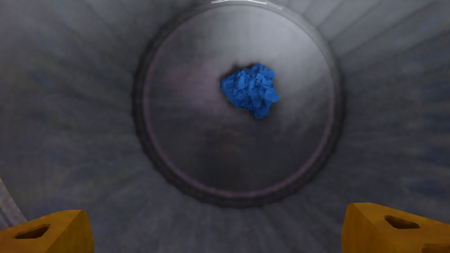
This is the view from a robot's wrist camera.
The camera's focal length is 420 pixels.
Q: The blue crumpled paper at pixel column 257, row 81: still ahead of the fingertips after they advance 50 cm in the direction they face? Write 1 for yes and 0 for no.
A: 0
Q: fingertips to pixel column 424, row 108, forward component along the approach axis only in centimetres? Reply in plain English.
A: Depth-wise, along the approach, pixel column 424, row 108 lies in front of the fingers by 14.3 cm.
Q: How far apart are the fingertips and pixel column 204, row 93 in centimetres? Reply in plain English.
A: The separation between the fingertips and pixel column 204, row 93 measures 28.6 cm.
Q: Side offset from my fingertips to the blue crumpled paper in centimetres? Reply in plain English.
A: The lateral shift required before the jaws line up with the blue crumpled paper is 3.9 cm right.
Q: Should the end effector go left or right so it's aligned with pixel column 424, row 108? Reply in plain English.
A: Relative to the gripper, pixel column 424, row 108 is on the right.
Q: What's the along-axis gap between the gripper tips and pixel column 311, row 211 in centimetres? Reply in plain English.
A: The fingertips would come level with pixel column 311, row 211 after a forward move of 14.8 cm.
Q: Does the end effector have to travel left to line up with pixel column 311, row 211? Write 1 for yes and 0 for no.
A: 0
